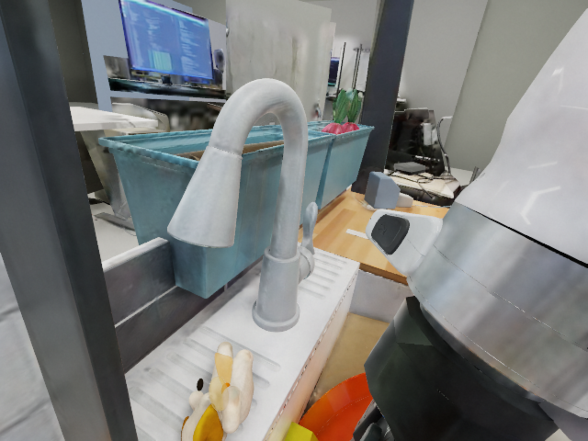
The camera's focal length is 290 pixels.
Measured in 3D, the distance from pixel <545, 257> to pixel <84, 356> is seventeen centimetres.
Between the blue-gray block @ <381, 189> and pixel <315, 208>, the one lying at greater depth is the blue-gray block @ <381, 189>.
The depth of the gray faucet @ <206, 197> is fifteen centimetres.
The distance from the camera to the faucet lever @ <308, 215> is thirty centimetres.
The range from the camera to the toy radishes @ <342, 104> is fifty-one centimetres.
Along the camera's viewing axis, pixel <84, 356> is eleven centimetres out.
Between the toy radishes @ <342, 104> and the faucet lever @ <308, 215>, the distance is thirty centimetres.
